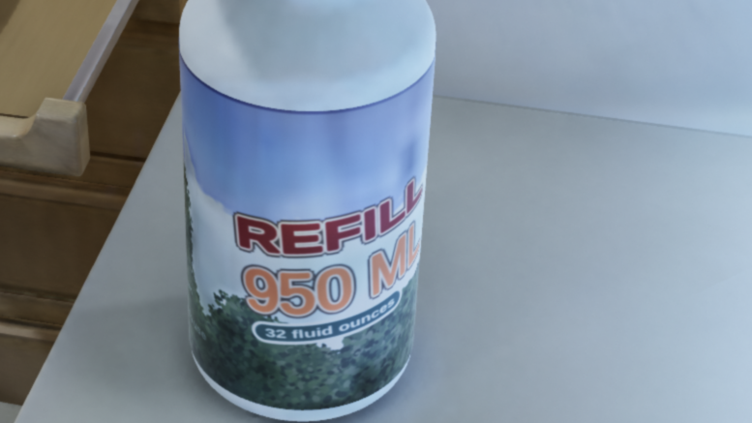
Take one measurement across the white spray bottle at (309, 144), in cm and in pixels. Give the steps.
True size ≈ 8.3 cm
Edges: (182, 144), (428, 144)
Apparent size = 428 - 182 = 246 px
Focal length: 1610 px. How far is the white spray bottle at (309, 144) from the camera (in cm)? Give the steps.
Depth = focal length × true size / apparent size = 1610 × 8.3 / 246 = 54.3 cm
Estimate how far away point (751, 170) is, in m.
0.727
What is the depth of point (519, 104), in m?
0.766
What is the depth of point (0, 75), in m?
0.924
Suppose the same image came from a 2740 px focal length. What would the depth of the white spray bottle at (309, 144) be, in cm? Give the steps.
Depth = focal length × true size / apparent size = 2740 × 8.3 / 246 = 92.4 cm
